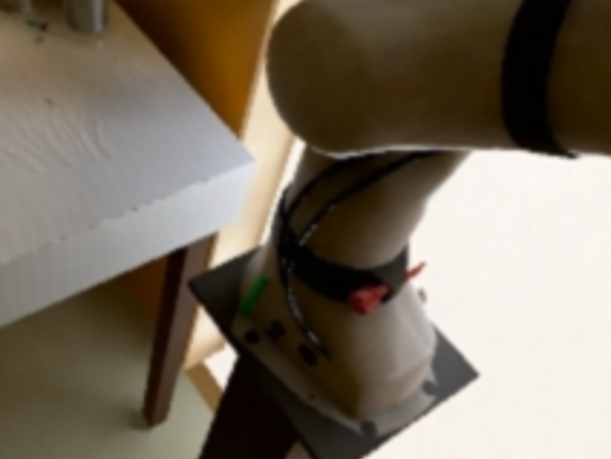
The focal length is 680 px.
Query: Identify whichever of the spot at column 606, row 41 and the spot at column 21, row 301 lies farther from the camera.
[1] the spot at column 606, row 41 [2] the spot at column 21, row 301
Result: [2]
Query: Need depth of the spot at column 416, row 18 from the camera.
[1] 1.614 m [2] 0.983 m [3] 0.599 m [4] 0.365 m
Result: [4]
Query: How far from the camera would you say the spot at column 162, row 24 is?
[1] 1.473 m [2] 0.705 m [3] 1.019 m
Result: [3]
Query: Say the depth of the spot at column 110, row 128.
[1] 5.523 m [2] 2.899 m [3] 1.522 m [4] 0.799 m
Result: [4]
